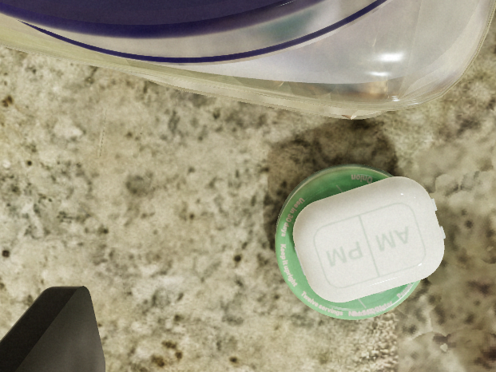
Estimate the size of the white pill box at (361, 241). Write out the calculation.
Physical size ≈ 5.9 cm
Opposite edges: (299, 262), (436, 218)
Size in the image = √((436 − 299)² + (262 − 218)²) = 144 px
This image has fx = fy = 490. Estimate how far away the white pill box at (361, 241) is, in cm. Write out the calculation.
Distance from the camera = focal length × physical size ÷ size in the image = 490 × 5.9 ÷ 144 = 20.1 cm
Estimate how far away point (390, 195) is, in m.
0.196
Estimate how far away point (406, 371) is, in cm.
24.5
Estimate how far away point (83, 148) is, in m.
0.238
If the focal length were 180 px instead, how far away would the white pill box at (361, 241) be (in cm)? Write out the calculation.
Distance from the camera = focal length × physical size ÷ size in the image = 180 × 5.9 ÷ 144 = 7.4 cm
